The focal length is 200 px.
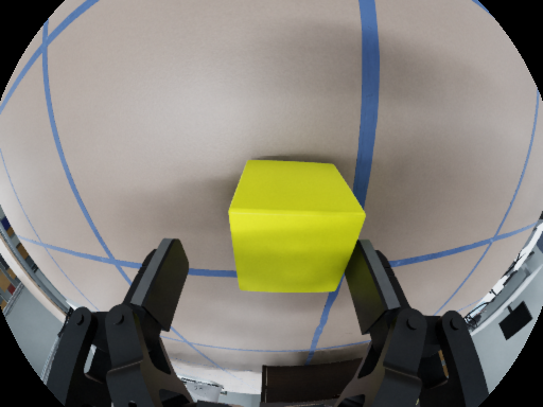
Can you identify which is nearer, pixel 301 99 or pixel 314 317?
pixel 301 99

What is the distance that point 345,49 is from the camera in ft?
0.243

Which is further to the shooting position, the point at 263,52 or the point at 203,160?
the point at 203,160

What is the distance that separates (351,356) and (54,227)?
24.00 inches

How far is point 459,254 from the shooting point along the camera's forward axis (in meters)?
0.155

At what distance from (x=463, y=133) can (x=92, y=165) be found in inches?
10.89

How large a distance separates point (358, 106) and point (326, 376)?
1.692ft

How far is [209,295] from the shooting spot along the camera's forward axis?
186mm

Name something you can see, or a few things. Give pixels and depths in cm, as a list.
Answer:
- yellow block [310, 207]: 6.9 cm

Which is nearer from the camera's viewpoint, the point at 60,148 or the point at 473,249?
the point at 60,148

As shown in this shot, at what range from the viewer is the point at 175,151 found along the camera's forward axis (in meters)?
0.106

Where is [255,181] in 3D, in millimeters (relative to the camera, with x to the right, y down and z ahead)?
(-7, -9, 84)

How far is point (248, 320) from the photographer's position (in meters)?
0.215

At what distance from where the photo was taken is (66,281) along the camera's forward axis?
24.5 centimetres

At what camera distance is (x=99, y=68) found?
0.072 meters

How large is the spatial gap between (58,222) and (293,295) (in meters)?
0.295

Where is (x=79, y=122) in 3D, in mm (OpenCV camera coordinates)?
(-143, -60, 90)

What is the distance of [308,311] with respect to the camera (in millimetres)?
198
